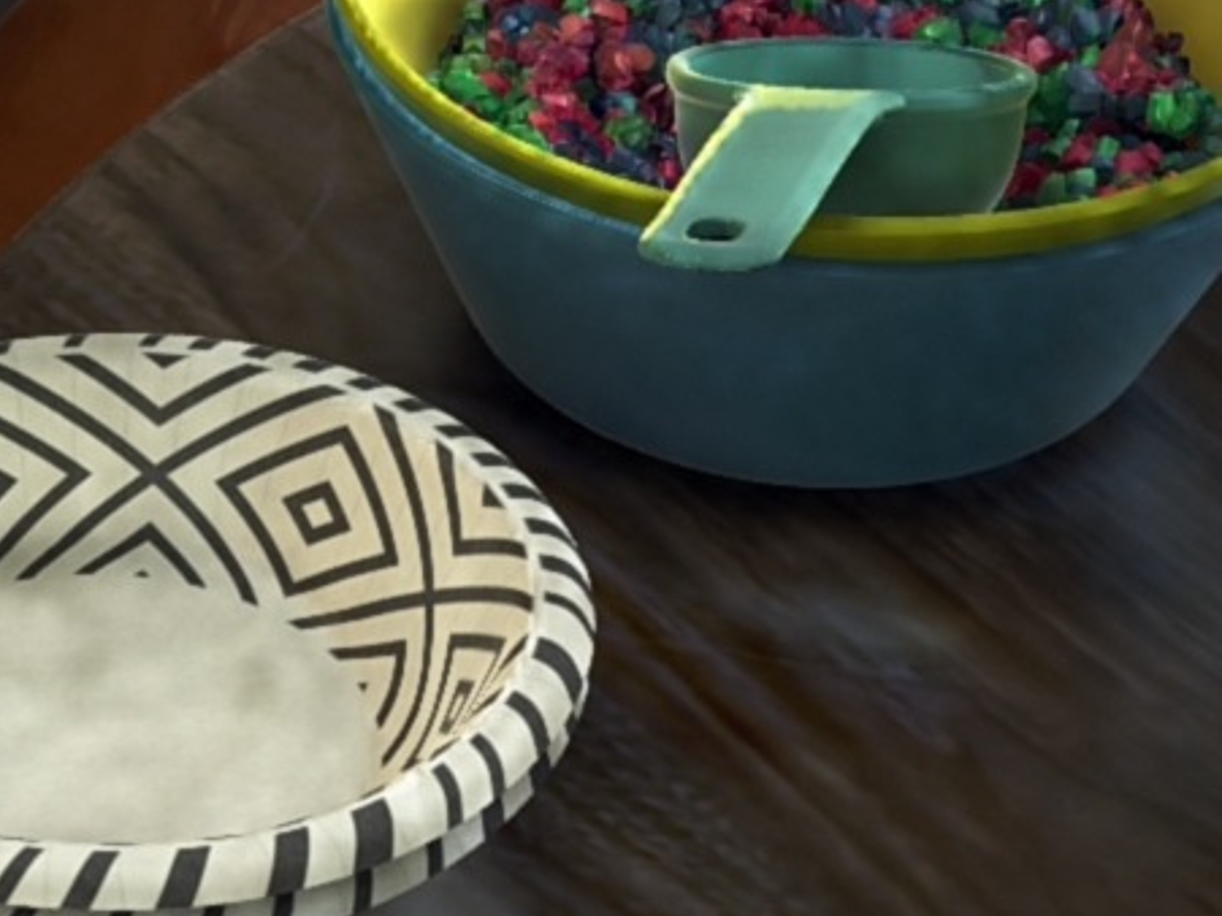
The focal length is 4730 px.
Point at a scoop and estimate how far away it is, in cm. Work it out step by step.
Position in the image: (778, 128)
Edges: (680, 155), (1018, 155)
Size in pixels = 1018 - 680 = 338 px
True size ≈ 5.7 cm
Distance = focal length × true size / size in pixels = 4730 × 5.7 / 338 = 79.8 cm
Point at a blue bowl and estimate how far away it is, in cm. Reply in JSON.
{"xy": [865, 348], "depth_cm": 76.3}
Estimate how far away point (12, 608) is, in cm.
77.1
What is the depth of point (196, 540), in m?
0.777
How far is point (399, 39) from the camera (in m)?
0.830
